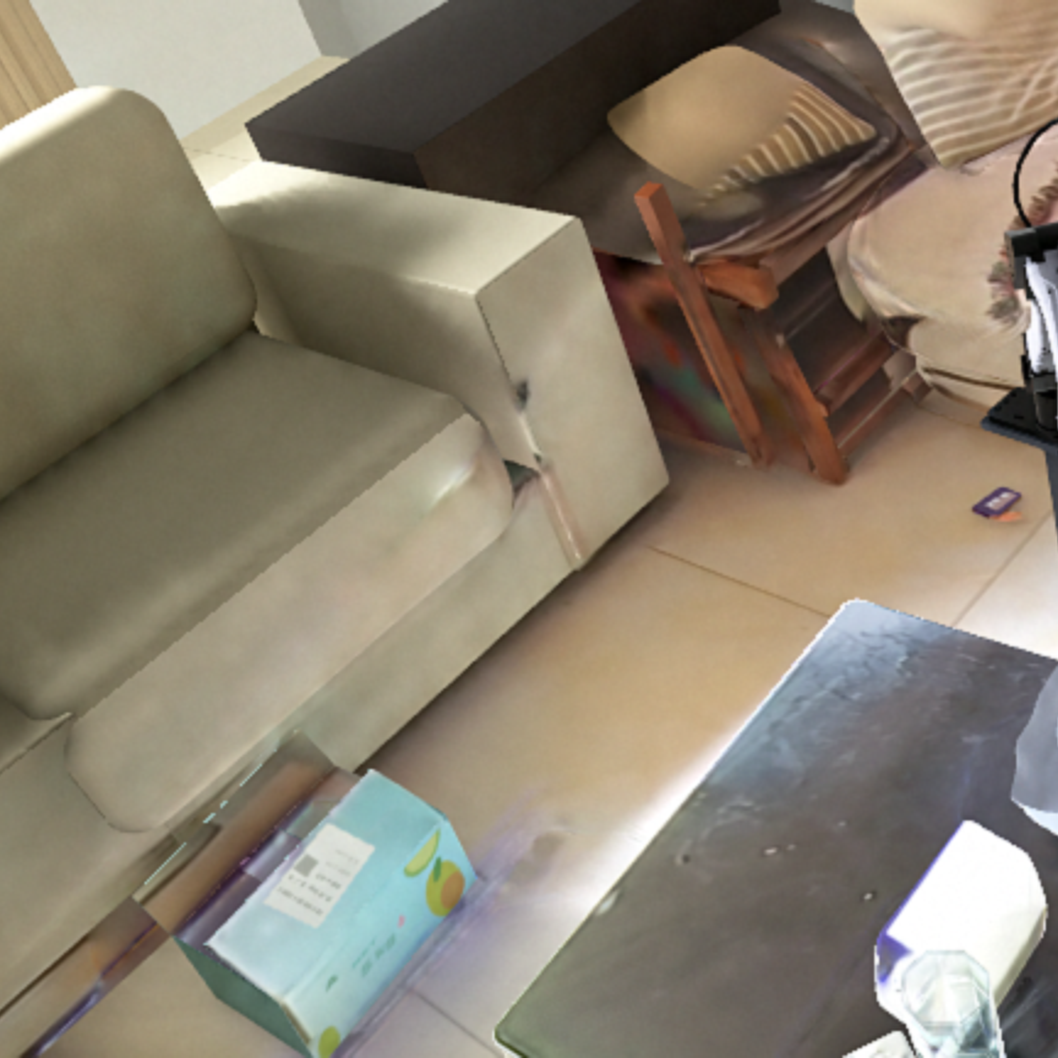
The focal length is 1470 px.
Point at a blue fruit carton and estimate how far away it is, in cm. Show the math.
Position in the image: (402, 860)
Edge pixels: (215, 994), (393, 781)
Apparent size = √((393 - 215)² + (994 - 781)²) = 278 px
Physical size ≈ 35.4 cm
Depth = focal length · physical size / apparent size = 1470 · 35.4 / 278 = 187.2 cm
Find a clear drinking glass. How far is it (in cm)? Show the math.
Position in the image: (931, 983)
Edge pixels: (901, 1004), (993, 1004)
Apparent size = 993 - 901 = 92 px
Physical size ≈ 6.5 cm
Depth = focal length · physical size / apparent size = 1470 · 6.5 / 92 = 103.9 cm
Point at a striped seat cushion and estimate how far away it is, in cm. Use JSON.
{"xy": [691, 108], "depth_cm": 249.6}
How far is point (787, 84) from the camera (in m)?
2.47
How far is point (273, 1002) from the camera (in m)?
1.77
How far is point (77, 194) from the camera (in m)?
2.19
